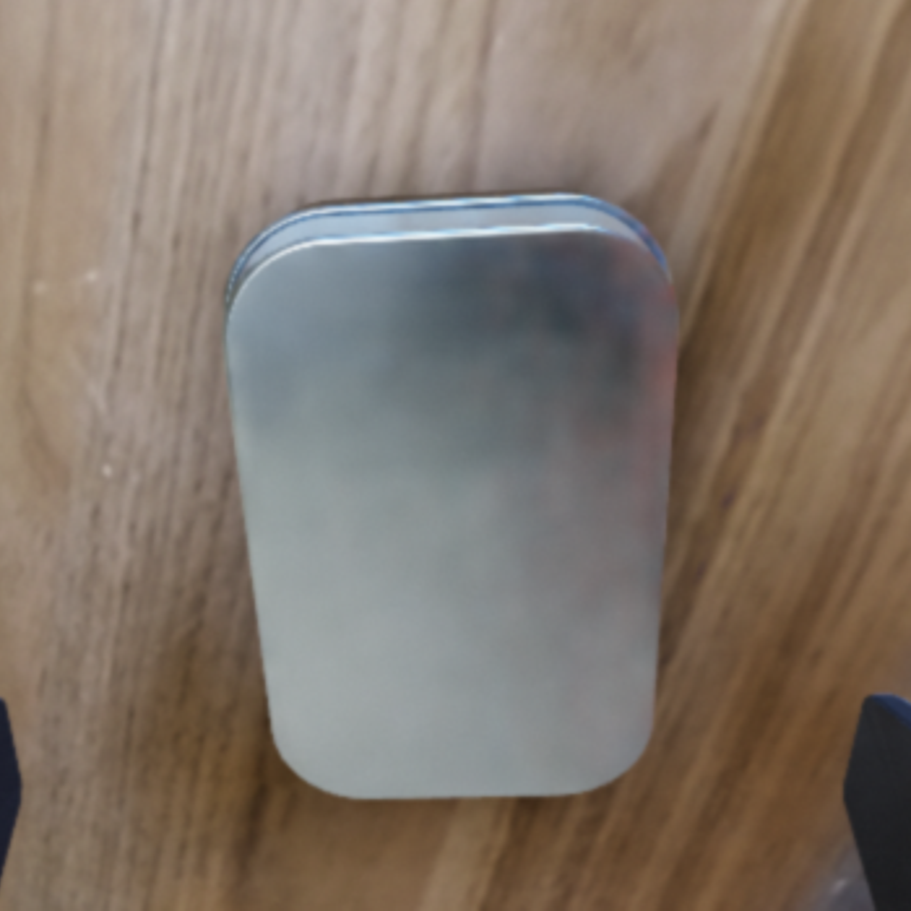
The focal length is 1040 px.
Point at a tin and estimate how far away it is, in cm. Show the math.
Position in the image: (451, 610)
Endpoints: (242, 498), (668, 489)
Size in the image = √((668 - 242)² + (498 - 489)²) = 426 px
Real size ≈ 6.0 cm
Distance from the camera = focal length × real size / size in the image = 1040 × 6.0 / 426 = 14.6 cm
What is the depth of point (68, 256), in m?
0.16
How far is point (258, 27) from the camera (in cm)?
14.1
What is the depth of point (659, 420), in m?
0.14
